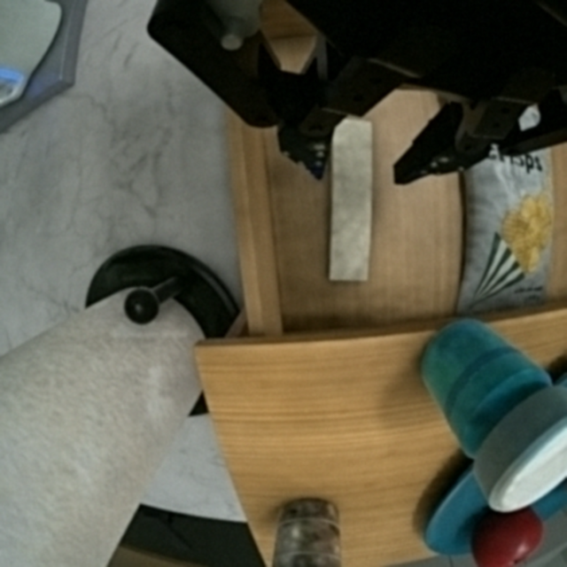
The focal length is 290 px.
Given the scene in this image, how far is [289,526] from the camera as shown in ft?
0.456

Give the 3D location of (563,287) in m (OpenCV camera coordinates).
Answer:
(0.302, 0.004, 0.209)

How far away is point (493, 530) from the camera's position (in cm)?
12.8

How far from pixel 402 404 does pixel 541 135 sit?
0.139 meters

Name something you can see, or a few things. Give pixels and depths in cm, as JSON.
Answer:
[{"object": "black roll holder", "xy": [187, 287], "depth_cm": 27.5}, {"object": "white bar", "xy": [357, 145], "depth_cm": 19.1}]

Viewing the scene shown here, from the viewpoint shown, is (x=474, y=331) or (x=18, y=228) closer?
(x=474, y=331)

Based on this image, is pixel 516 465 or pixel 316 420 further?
pixel 316 420

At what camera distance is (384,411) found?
0.451ft

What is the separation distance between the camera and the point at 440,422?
137mm

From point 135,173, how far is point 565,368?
16.08 inches

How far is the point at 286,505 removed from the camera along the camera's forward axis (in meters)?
0.159

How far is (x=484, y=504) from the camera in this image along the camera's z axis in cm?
15.5

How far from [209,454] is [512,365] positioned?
387 millimetres

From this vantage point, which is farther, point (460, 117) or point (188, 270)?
point (188, 270)

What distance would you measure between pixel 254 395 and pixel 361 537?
183 mm

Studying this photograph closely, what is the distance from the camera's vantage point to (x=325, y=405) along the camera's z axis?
139mm

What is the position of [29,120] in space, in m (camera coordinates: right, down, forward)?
(-0.356, -0.228, 0.248)

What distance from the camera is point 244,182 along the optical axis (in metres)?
0.141
